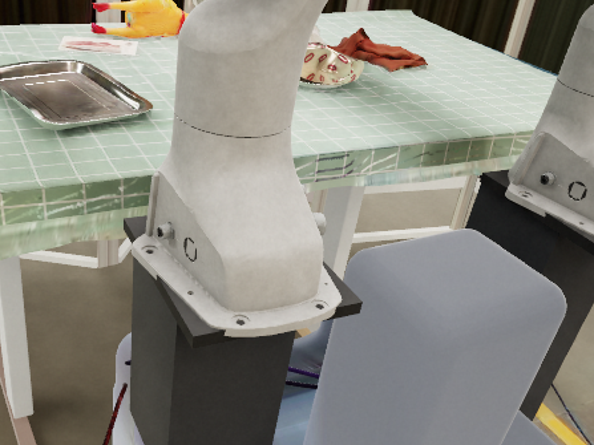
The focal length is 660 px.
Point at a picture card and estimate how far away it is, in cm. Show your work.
Position in the image: (116, 47)
Edges: (61, 42), (136, 48)
Size in the image = sqrt((136 - 61)^2 + (48 - 42)^2) = 75 px
Actual size ≈ 14.1 cm
Depth = focal length * actual size / size in the image = 660 * 14.1 / 75 = 124.1 cm
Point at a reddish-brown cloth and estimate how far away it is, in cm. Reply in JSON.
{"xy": [379, 53], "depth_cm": 129.9}
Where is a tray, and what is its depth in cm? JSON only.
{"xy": [71, 102], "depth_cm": 98.7}
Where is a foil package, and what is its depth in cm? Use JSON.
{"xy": [316, 55], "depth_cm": 114.1}
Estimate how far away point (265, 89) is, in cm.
54.7
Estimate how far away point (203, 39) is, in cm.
53.5
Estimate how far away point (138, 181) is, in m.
0.81
